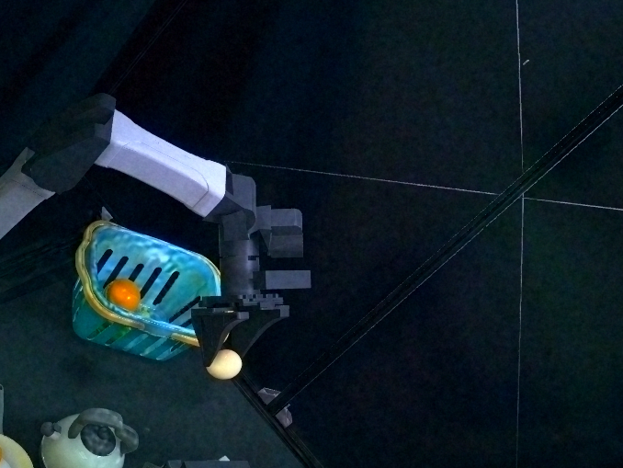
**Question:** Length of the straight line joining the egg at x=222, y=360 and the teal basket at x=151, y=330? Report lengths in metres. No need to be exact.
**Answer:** Somewhere around 0.2 meters.

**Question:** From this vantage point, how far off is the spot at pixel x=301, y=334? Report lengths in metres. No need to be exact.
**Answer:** Looks like 2.0 meters.

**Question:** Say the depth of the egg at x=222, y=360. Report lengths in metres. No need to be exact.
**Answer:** I'd estimate 1.7 meters.

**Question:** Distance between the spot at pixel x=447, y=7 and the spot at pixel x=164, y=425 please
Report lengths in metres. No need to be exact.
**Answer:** It comes to 0.8 meters.

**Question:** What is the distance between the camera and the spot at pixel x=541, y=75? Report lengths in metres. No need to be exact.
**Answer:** That's 1.7 meters.

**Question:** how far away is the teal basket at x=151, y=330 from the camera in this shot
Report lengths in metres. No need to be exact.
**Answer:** That's 1.9 meters.

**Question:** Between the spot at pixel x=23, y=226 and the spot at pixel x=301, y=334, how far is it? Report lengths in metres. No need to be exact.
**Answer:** 0.5 meters

